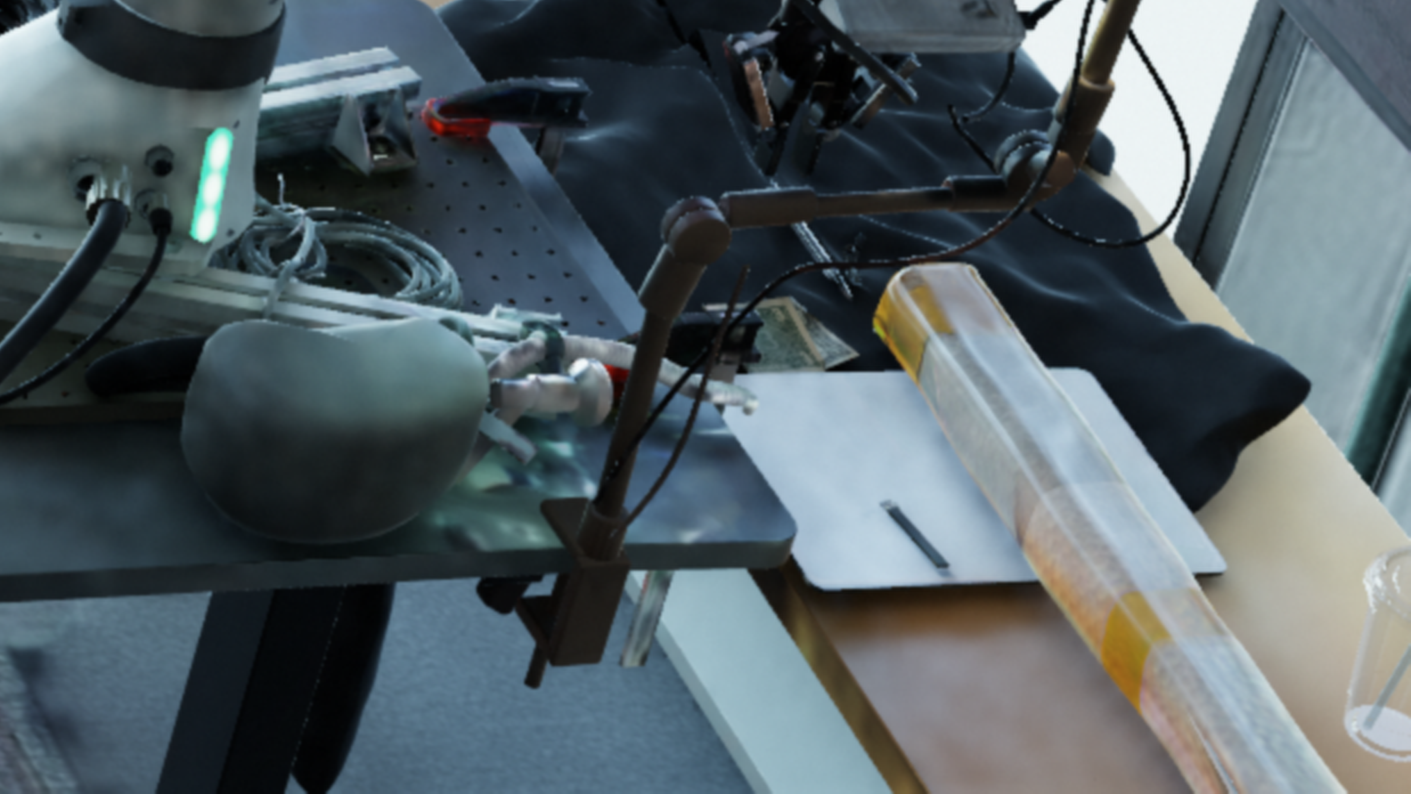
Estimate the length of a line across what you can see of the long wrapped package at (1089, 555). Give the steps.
Actual span ≈ 7.8 cm
Endpoints: (1044, 587), (1148, 514)
Span in pixels = √((1148 - 1044)² + (587 - 514)²) = 127 px
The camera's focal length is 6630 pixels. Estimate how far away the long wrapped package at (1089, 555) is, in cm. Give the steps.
Distance from the camera = focal length × actual span / span in pixels = 6630 × 7.8 / 127 = 407.2 cm
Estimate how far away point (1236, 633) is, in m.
4.108
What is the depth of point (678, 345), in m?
4.008
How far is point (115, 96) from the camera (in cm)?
384.1
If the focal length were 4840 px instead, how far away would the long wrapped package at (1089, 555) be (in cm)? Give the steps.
Distance from the camera = focal length × actual span / span in pixels = 4840 × 7.8 / 127 = 297.3 cm
